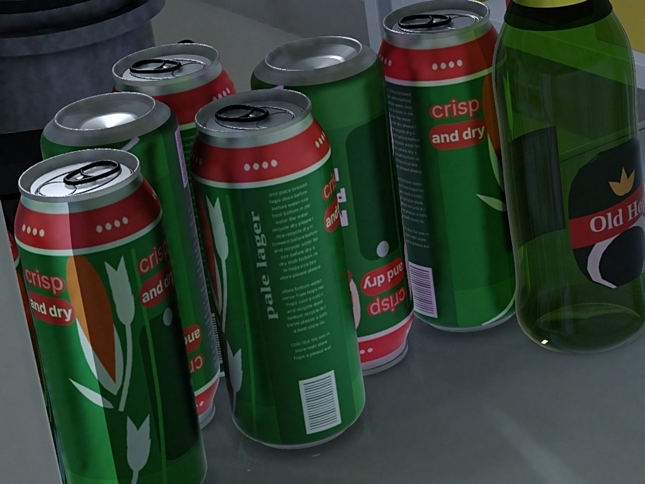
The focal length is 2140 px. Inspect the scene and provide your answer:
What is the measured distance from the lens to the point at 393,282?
1.08 meters

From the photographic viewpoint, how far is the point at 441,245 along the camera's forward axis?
43.07 inches

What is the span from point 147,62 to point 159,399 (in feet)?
0.66

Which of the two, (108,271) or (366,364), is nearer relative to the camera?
(108,271)

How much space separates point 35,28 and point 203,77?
574 millimetres

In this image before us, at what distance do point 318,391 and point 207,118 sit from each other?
0.14 metres

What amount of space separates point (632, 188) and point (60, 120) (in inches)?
11.04

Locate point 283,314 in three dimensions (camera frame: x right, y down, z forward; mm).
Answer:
(-18, 33, 993)

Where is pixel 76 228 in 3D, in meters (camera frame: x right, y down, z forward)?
(-0.106, -0.006, 0.922)

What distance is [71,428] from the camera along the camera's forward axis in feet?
3.17

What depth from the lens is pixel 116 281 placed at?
932 mm

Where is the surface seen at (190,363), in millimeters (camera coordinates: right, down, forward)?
(-64, 59, 1040)

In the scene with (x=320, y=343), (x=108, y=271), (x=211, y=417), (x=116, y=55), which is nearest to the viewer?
(x=108, y=271)

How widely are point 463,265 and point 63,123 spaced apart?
0.730 ft

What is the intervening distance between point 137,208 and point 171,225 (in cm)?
8.1

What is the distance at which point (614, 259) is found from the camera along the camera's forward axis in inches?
41.66

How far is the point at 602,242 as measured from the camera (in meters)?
1.05

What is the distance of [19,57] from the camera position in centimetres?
161.1

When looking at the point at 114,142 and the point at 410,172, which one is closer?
the point at 114,142

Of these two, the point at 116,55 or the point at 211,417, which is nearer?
the point at 211,417

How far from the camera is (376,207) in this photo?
1.06m

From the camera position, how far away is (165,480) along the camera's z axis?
3.199ft

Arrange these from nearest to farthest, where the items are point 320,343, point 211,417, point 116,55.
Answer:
point 320,343
point 211,417
point 116,55
